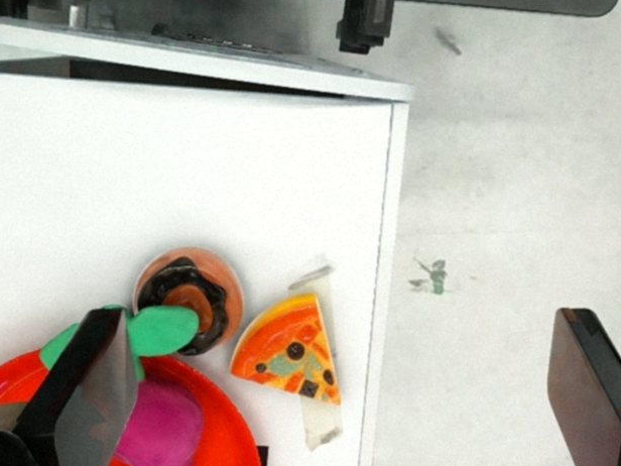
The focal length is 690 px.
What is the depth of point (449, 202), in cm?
126.6
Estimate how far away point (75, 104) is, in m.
0.363
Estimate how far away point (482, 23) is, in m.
1.199
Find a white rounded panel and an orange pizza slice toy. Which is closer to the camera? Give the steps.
White rounded panel: pixel (284, 74), depth ≈ 32.9 cm
Orange pizza slice toy: pixel (307, 368), depth ≈ 39.6 cm
Comparison: 32.9 < 39.6
Closer to the camera: white rounded panel
